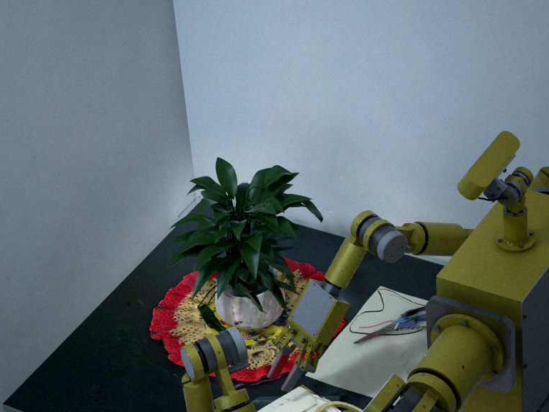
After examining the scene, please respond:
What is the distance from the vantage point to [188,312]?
15.136 ft

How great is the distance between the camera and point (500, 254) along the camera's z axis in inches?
148.89

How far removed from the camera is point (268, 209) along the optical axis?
14.303 ft

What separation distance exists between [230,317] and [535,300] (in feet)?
3.19

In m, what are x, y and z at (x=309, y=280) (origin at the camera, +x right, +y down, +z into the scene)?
(0.069, 0.146, 4.248)

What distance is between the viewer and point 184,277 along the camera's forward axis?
470.5 centimetres

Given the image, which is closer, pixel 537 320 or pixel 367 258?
pixel 537 320

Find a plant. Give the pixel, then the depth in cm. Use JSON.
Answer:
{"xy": [250, 203], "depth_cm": 451.1}

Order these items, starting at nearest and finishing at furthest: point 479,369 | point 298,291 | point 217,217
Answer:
point 479,369 → point 217,217 → point 298,291

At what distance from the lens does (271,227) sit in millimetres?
4359

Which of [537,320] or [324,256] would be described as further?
[324,256]

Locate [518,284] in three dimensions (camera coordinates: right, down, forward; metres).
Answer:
(0.417, 0.134, 3.711)

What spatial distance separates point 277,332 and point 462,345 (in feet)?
3.04

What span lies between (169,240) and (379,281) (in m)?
0.50

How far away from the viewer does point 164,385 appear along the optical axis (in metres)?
4.44

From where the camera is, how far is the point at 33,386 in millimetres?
4473

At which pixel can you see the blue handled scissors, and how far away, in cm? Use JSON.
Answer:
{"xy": [409, 324], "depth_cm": 452.1}

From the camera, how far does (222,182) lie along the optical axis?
448.2cm

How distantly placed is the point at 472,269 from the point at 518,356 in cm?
16.9
